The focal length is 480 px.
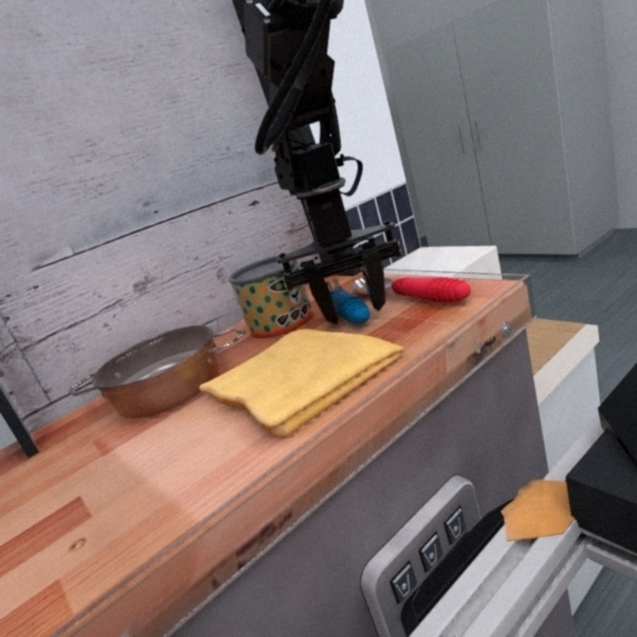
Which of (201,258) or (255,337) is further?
(201,258)

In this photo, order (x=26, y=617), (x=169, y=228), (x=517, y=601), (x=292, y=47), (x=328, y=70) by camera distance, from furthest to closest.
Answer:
(x=169, y=228), (x=328, y=70), (x=292, y=47), (x=26, y=617), (x=517, y=601)

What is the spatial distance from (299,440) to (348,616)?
132 mm

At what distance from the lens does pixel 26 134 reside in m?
0.392

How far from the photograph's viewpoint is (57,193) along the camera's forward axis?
0.409 meters

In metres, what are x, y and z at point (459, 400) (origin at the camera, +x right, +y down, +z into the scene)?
(0.107, 0.062, 0.369)

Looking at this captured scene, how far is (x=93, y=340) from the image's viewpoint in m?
0.439

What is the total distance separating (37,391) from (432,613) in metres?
0.381

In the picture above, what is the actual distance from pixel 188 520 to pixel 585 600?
943mm

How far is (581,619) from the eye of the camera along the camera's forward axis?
0.862 m

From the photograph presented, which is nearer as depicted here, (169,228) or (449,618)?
(449,618)

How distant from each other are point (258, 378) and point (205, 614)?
0.484ft

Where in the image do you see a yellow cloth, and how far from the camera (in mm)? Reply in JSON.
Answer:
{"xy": [338, 363], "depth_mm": 334}

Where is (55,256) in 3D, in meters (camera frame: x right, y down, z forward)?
(-0.224, -0.053, 0.414)

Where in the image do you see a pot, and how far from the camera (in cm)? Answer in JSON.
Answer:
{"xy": [167, 359], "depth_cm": 45.2}

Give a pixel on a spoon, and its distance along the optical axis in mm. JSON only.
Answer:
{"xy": [454, 289], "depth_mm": 390}

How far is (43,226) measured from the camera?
406 mm

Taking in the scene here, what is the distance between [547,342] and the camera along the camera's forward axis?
2.478ft

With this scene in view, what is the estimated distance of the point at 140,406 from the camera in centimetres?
36.7

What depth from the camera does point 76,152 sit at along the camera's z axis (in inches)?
16.34
